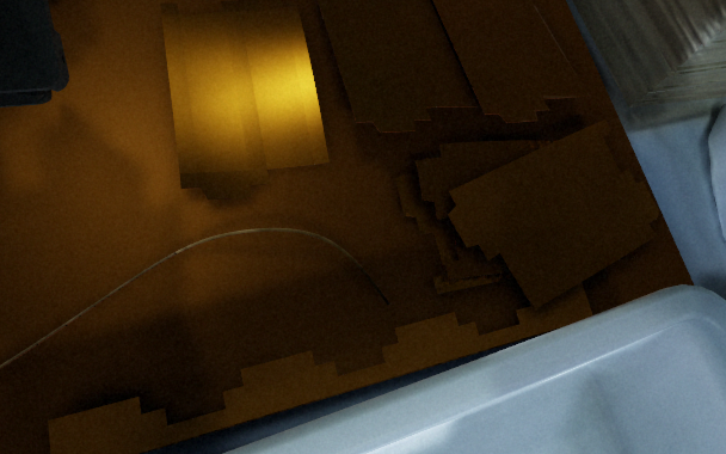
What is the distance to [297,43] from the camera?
0.975ft

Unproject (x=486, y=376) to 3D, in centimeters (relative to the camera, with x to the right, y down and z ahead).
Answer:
(4.7, 5.8, 18.5)

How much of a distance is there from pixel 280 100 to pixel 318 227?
0.261 ft

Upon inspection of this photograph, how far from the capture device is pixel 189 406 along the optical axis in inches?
9.07

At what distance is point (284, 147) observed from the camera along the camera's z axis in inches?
11.05

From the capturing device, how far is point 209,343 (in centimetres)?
24.1

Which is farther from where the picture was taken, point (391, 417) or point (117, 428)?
point (117, 428)

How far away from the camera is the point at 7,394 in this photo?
217 millimetres

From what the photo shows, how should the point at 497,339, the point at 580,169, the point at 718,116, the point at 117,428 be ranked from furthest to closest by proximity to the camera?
the point at 718,116, the point at 580,169, the point at 497,339, the point at 117,428

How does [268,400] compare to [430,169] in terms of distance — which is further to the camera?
[430,169]

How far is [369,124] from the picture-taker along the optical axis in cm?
30.0

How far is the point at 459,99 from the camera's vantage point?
0.969 ft

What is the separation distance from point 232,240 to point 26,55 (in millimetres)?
128

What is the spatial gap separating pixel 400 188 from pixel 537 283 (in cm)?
9.6

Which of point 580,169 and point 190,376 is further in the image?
point 580,169

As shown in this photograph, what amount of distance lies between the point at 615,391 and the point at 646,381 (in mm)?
22

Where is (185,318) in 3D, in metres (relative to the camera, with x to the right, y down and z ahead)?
(-0.088, 0.046, 0.242)

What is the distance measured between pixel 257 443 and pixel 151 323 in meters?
0.10

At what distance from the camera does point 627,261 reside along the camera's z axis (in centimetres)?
30.8

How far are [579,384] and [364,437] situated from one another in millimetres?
168

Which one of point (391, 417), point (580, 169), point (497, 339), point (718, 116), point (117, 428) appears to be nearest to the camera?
point (391, 417)

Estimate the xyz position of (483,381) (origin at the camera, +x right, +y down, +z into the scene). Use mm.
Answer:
(46, 59, 184)

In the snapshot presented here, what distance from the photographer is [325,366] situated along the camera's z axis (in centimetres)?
24.8
